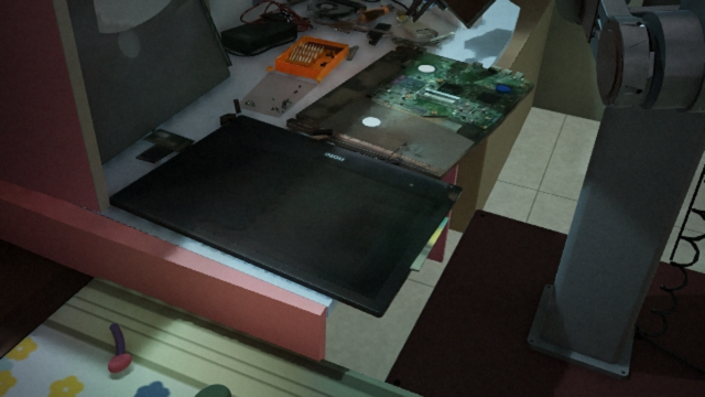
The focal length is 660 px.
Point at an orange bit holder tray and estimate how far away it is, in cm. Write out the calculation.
Position in the image: (281, 65)
Opposite edges: (282, 53), (337, 65)
Size in pixels = sqrt((337 - 282)^2 + (65 - 53)^2) = 56 px
Real size ≈ 9.9 cm
Distance from the camera = focal length * real size / size in pixels = 660 * 9.9 / 56 = 116.7 cm
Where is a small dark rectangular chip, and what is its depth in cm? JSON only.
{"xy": [162, 138], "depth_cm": 93.5}
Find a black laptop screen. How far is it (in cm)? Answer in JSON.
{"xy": [337, 215], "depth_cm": 79.6}
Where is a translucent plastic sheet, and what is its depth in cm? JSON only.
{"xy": [259, 92], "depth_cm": 106.9}
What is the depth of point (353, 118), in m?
0.994
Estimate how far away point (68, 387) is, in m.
0.673
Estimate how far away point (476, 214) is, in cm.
153.6
